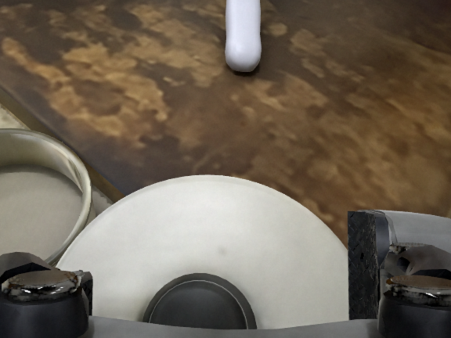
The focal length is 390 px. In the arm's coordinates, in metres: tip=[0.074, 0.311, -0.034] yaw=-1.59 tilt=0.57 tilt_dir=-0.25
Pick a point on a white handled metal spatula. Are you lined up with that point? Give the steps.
White handled metal spatula: at (246, 18)
Spot straight below the gripper: (208, 312)
Gap right in the picture ≈ 0.035 m
Gap up in the picture ≈ 0.242 m
Picture right, in the arm's axes = (cos(yaw), sin(yaw)) = (cos(-1.59), sin(-1.59)) = (-0.019, -1.000)
Picture up, in the arm's axes = (-sin(yaw), cos(yaw)) = (1.000, -0.019)
Move = gap right × picture right + gap up × picture up = 0.035 × (-0.019, -1.000) + 0.242 × (1.000, -0.019) = (0.241, -0.040) m
Goal = tip + move = (0.074, 0.311) + (0.241, -0.040) = (0.315, 0.271) m
Distance to move = √(0.241² + (-0.040)²) = 0.244 m
Lined up (within 0.02 m)? 0.244 ≥ 0.02, so no
